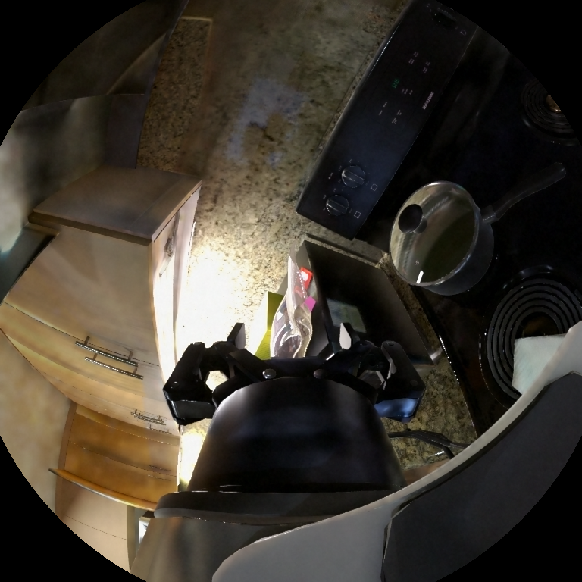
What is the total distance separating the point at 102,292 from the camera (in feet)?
1.04

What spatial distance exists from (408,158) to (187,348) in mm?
523

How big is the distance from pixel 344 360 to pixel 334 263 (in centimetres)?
42.2

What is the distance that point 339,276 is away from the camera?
0.49 meters

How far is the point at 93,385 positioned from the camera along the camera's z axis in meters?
0.70

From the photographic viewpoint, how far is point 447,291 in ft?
1.06

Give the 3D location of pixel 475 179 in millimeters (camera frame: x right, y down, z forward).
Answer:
(393, -236, 320)

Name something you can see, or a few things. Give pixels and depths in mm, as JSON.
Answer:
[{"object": "stove knob", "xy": [349, 177], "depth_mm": 393}, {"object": "glass pot lid", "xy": [450, 220], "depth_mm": 273}, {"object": "black pot", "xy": [466, 273], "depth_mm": 272}]

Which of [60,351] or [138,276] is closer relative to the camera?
[138,276]

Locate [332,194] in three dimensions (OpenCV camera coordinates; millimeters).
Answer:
(88, -206, 442)

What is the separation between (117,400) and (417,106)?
1592 mm

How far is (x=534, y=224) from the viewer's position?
19.7cm

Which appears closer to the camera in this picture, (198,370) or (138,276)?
(198,370)

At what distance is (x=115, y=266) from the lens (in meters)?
0.28

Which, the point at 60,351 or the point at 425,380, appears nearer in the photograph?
the point at 425,380

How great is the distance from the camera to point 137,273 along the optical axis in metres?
0.30

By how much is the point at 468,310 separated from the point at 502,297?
7.4 centimetres

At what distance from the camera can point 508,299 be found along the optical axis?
24.0 cm
